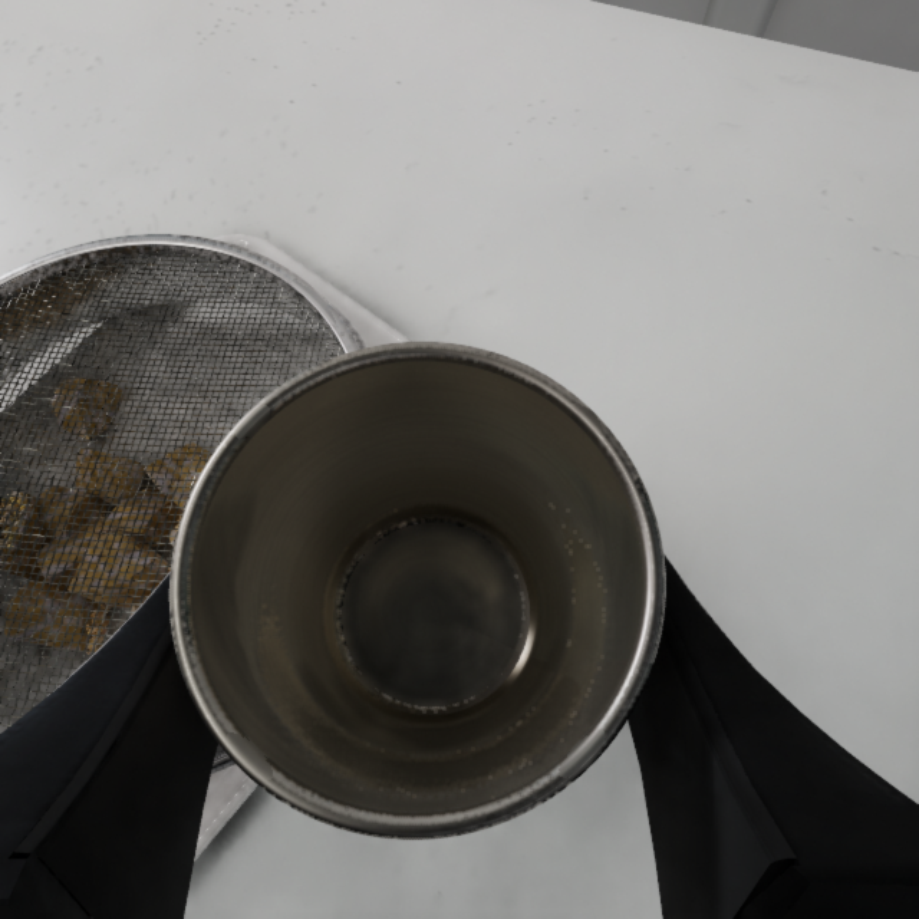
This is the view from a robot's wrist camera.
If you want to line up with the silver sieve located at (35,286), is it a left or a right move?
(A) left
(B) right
A

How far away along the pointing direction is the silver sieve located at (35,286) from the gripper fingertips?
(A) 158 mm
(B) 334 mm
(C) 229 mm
A

